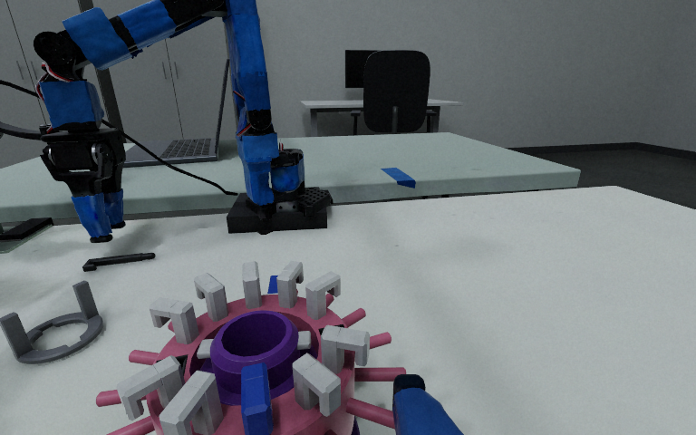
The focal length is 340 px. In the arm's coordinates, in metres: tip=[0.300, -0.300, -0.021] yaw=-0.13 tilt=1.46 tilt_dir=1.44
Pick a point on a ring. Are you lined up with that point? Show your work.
Ring: at (14, 336)
Spot straight below the gripper: (361, 403)
Gap right in the picture ≈ -0.221 m
Gap up in the picture ≈ 0.090 m
Picture right, in the arm's axes = (cos(yaw), sin(yaw)) = (cos(-0.13), sin(-0.13)) = (0.992, -0.130)
Picture up, in the arm's axes = (-sin(yaw), cos(yaw)) = (0.130, 0.992)
Move = gap right · picture right + gap up · picture up = -0.221 · (0.992, -0.130) + 0.090 · (0.130, 0.992) = (-0.208, 0.118) m
Goal = tip + move = (0.300, -0.300) + (-0.208, 0.118) = (0.092, -0.182) m
Distance to move = √((-0.208)² + 0.118²) = 0.239 m
Lined up (within 0.02 m)? 0.239 ≥ 0.02, so no
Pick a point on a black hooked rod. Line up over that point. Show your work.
Black hooked rod: at (103, 261)
Spot straight below the gripper: (361, 403)
Gap right in the picture ≈ -0.252 m
Gap up in the picture ≈ 0.217 m
Picture right, in the arm's axes = (cos(yaw), sin(yaw)) = (cos(-0.13), sin(-0.13)) = (0.992, -0.130)
Picture up, in the arm's axes = (-sin(yaw), cos(yaw)) = (0.130, 0.992)
Move = gap right · picture right + gap up · picture up = -0.252 · (0.992, -0.130) + 0.217 · (0.130, 0.992) = (-0.222, 0.248) m
Goal = tip + move = (0.300, -0.300) + (-0.222, 0.248) = (0.078, -0.052) m
Distance to move = √((-0.222)² + 0.248²) = 0.333 m
Lined up already (within 0.02 m)? 0.333 ≥ 0.02, so no
